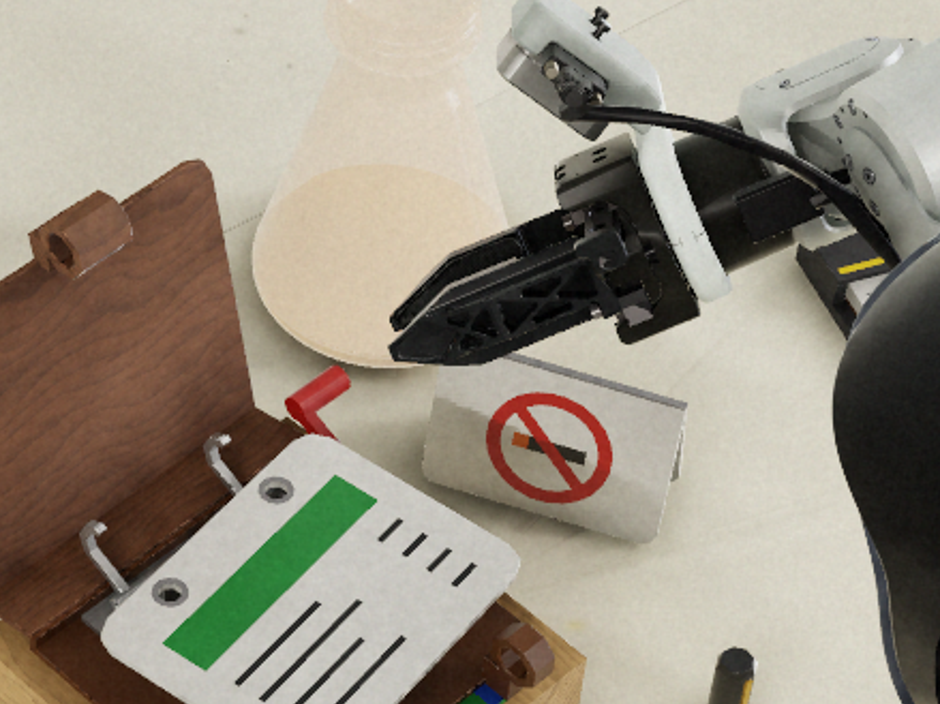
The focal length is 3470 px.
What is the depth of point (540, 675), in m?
1.119
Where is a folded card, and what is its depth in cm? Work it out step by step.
Position in the image: (499, 437)
Endpoints: (432, 406), (678, 477)
Apparent span = √((678 − 432)² + (477 − 406)²) = 256 px
Physical span ≈ 9.4 cm
Distance = focal length × physical span / apparent span = 3470 × 9.4 / 256 = 127.4 cm
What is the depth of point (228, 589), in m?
1.123
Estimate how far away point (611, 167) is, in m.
1.162
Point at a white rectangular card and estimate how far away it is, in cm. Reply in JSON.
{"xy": [307, 565], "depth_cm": 113.1}
